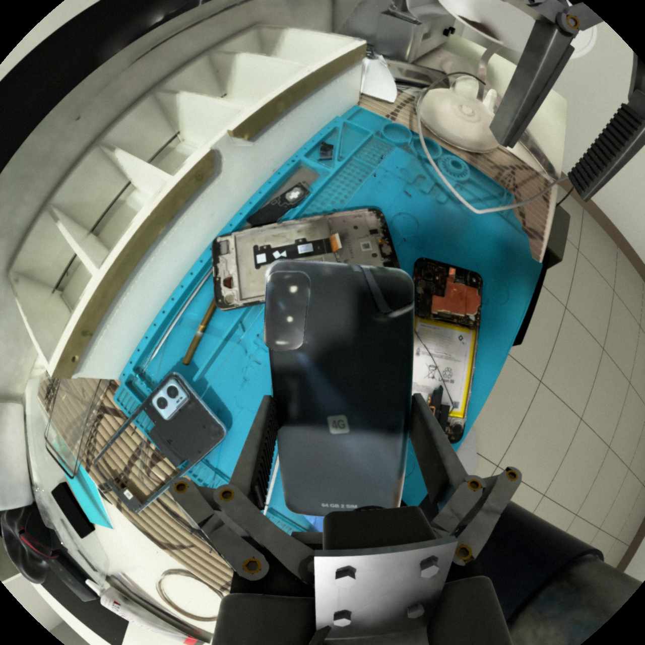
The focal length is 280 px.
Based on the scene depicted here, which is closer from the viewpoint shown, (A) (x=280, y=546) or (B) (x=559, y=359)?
(A) (x=280, y=546)

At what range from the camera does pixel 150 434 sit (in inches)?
8.31

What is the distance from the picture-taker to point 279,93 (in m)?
0.18

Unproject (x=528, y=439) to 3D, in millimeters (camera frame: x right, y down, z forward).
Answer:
(860, 488, 898)

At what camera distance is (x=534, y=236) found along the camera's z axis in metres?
0.27

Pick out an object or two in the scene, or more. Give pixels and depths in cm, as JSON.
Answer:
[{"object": "glass screen protector", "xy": [68, 437], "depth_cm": 21.9}, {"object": "dark phone back cover", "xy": [321, 338], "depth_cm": 14.6}, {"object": "translucent plastic bag", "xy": [36, 430], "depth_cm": 22.1}, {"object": "dark grey phone midframe", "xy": [186, 430], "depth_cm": 21.3}]

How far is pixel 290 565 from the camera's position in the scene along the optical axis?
64 mm

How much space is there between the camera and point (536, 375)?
0.95 m

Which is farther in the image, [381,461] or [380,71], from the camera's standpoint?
[380,71]

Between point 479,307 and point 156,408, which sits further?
point 479,307

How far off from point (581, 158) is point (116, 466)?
1.500 feet

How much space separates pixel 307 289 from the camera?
14.2cm

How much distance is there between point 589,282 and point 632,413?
0.85 metres

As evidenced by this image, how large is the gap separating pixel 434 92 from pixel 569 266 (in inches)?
53.03

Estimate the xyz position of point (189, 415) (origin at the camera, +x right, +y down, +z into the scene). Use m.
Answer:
(-0.112, 0.078, 0.214)

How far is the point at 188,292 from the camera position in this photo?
24.9 cm

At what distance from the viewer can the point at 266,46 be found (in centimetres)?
25.7

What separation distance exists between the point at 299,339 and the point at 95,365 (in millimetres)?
195
